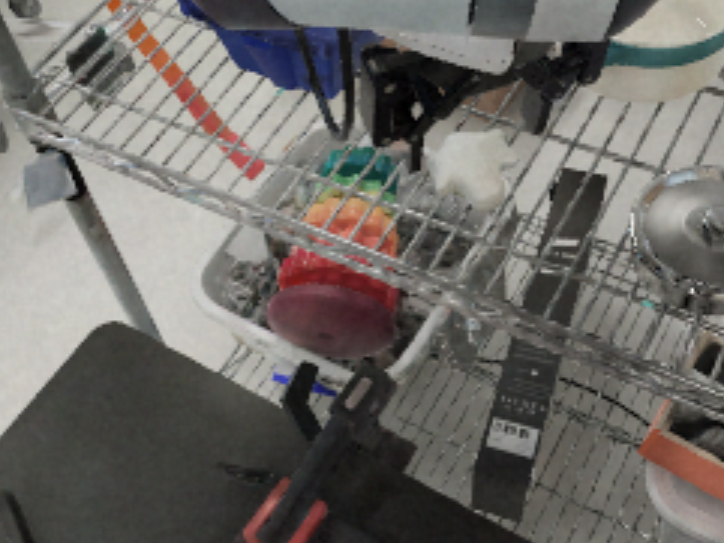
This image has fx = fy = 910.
Which is the more faraway one, the point at <383, 529> or the long black box near <518, 385>?
The long black box near <518, 385>

quick check: the point at <524, 193> or the point at <283, 418> closer to cam?
The point at <283, 418>

Any idea how far the point at <383, 529> is from the long black box near <518, 385>? No need to be exact.
63 cm

If you measured from the camera, would the point at <166, 256> or the point at <659, 208> be closer?
The point at <659, 208>

What's the range from the camera to the point at <488, 508>? No need to be exact.
108 cm

How far is the point at <235, 508> away from the point at <524, 193>? No need to be exact.
116 cm

